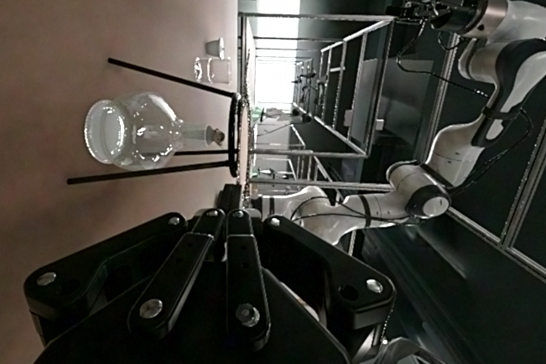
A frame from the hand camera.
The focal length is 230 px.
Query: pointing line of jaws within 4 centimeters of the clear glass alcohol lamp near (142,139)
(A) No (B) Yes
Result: A
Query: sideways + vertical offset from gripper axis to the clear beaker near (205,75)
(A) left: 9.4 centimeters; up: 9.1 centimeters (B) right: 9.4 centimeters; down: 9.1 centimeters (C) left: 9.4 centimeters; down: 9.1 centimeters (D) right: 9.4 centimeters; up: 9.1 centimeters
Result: A
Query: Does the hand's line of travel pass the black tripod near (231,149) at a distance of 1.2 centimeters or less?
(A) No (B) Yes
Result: A
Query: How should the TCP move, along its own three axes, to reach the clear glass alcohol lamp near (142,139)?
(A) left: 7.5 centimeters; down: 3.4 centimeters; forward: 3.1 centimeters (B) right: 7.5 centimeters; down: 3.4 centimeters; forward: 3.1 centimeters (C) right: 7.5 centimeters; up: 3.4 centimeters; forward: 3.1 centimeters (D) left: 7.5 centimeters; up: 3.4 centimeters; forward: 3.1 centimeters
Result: D
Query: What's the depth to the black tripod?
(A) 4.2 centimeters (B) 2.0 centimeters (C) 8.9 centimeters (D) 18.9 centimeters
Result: D
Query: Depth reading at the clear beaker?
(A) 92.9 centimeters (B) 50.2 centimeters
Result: B
